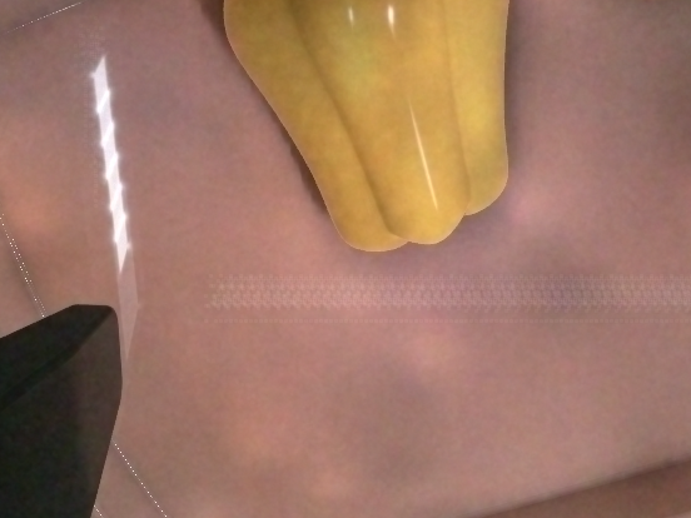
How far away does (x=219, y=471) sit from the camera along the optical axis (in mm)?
231

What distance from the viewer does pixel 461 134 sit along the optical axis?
0.601ft

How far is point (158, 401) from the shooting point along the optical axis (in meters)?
0.225

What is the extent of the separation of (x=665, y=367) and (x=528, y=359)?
2.7 cm

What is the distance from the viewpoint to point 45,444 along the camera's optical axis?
0.090 m

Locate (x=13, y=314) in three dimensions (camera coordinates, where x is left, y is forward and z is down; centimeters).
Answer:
(6.4, 21.2, 1.1)

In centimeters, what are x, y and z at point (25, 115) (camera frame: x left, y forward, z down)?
(5.9, 20.1, -2.6)

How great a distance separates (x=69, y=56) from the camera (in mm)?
196

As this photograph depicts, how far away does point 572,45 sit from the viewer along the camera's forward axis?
0.628 ft

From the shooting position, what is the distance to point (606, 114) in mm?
196

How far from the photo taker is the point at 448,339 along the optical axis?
216mm

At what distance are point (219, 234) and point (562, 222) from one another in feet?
0.214

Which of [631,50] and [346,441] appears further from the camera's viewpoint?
[346,441]

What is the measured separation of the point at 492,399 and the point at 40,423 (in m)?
0.145

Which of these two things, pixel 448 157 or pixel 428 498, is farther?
pixel 428 498

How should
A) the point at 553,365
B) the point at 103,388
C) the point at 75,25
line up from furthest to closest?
the point at 553,365
the point at 75,25
the point at 103,388
